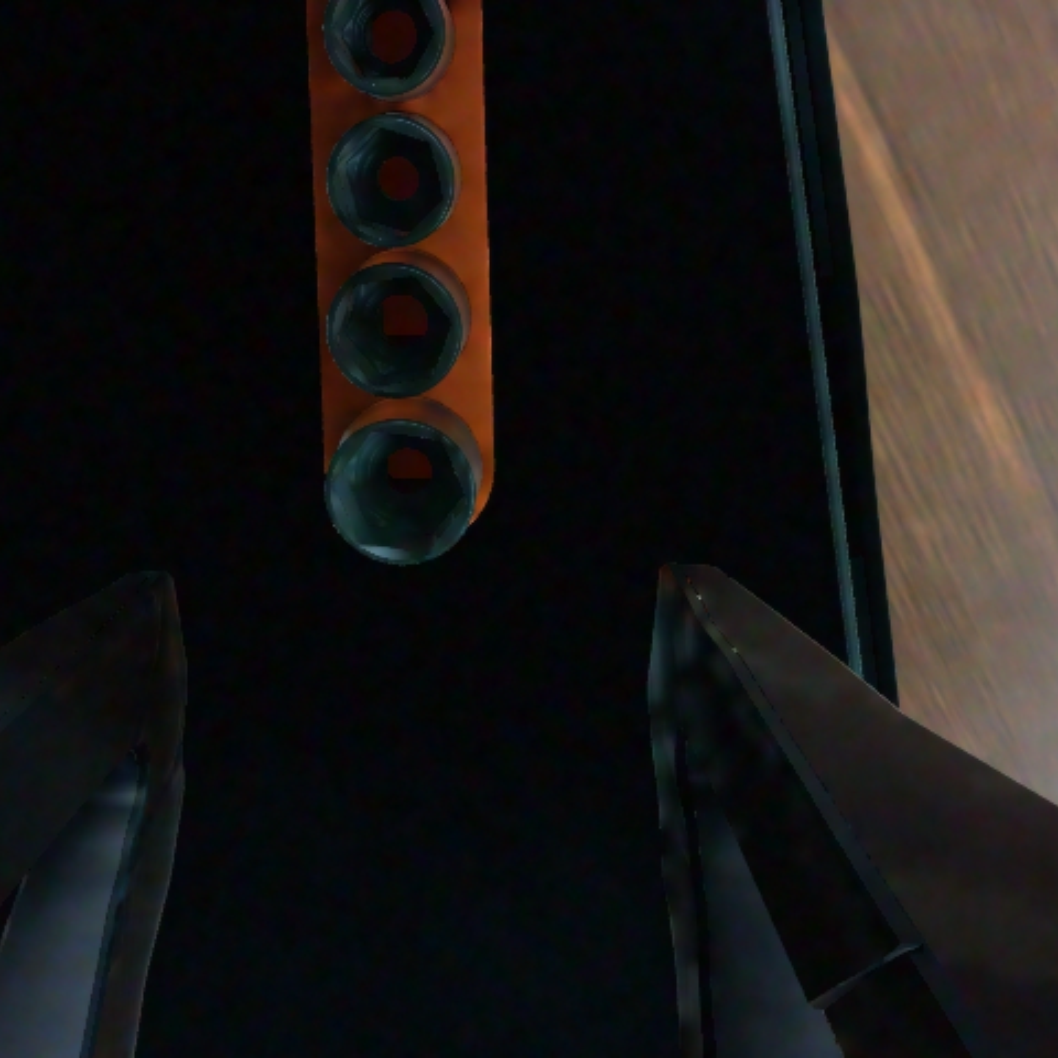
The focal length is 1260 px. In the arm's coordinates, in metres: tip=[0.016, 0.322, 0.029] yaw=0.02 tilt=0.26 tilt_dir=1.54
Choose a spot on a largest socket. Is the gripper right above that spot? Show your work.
Largest socket: at (426, 426)
Where the gripper would land: (429, 554)
Error right in the image ≈ 0.000 m
Error up in the image ≈ 0.013 m
Image right, in the arm's axes = (cos(yaw), sin(yaw)) = (cos(0.02), sin(0.02)) = (1.000, 0.020)
Image up, in the arm's axes = (-sin(yaw), cos(yaw)) = (-0.020, 1.000)
Move = error right × image right + error up × image up = 0.000 × (1.000, 0.020) + 0.013 × (-0.020, 1.000) = (0.000, 0.013) m
Goal = tip + move = (0.016, 0.322) + (0.000, 0.013) = (0.016, 0.335) m
Length of the move = √(0.000² + 0.013²) = 0.013 m
Lined up (within 0.02 m)? 0.013 < 0.02, so yes
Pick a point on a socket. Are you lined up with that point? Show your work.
Socket: at (413, 270)
Where the gripper would land: (429, 554)
Error right in the image ≈ 0.000 m
Error up in the image ≈ 0.029 m
Image right, in the arm's axes = (cos(yaw), sin(yaw)) = (cos(0.02), sin(0.02)) = (1.000, 0.020)
Image up, in the arm's axes = (-sin(yaw), cos(yaw)) = (-0.020, 1.000)
Move = error right × image right + error up × image up = 0.000 × (1.000, 0.020) + 0.029 × (-0.020, 1.000) = (-0.001, 0.029) m
Goal = tip + move = (0.016, 0.322) + (-0.001, 0.029) = (0.015, 0.351) m
Length of the move = √((-0.001)² + 0.029²) = 0.029 m
Lined up (within 0.02 m)? 0.029 ≥ 0.02, so no
